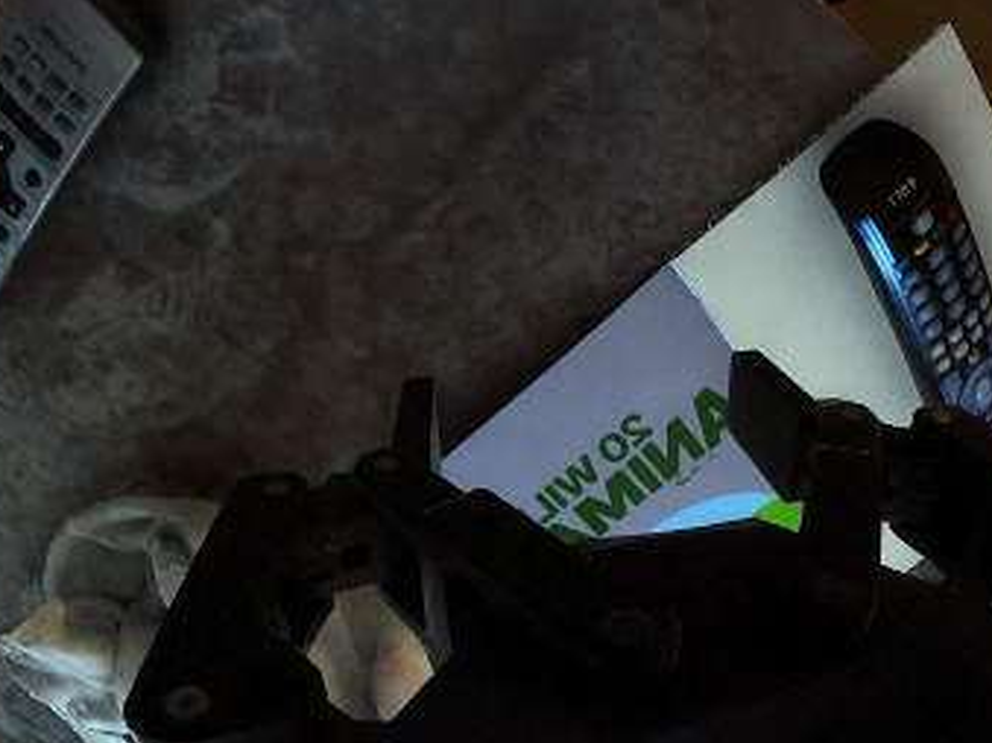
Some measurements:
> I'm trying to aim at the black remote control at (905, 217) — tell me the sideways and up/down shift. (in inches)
4.7 inches right, 1.5 inches up
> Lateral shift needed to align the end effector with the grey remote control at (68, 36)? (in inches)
6.0 inches left
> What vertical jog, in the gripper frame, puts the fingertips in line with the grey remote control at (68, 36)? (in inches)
3.8 inches up
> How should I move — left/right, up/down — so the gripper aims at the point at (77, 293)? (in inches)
6.9 inches left, 0.1 inches up
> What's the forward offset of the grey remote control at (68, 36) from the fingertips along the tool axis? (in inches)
2.0 inches
